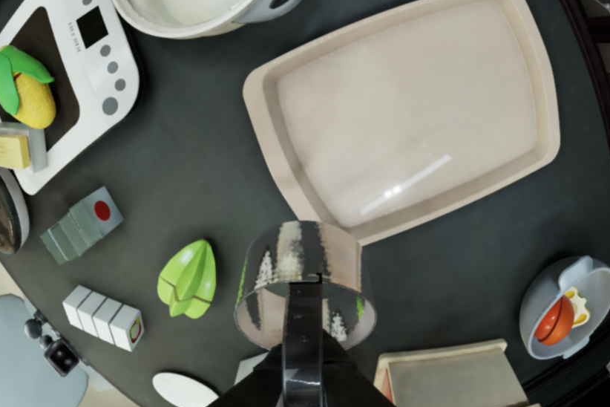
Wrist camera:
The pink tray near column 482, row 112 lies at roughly 212 millimetres from the camera.
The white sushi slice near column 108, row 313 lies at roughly 257 millimetres from the camera.
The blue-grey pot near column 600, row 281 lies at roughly 237 millimetres from the camera.
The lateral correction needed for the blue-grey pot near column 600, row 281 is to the right.
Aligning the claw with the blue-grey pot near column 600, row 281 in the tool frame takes 301 millimetres right and 83 millimetres down.
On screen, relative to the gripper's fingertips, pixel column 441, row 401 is lower.
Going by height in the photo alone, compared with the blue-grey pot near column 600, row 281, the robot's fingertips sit lower.
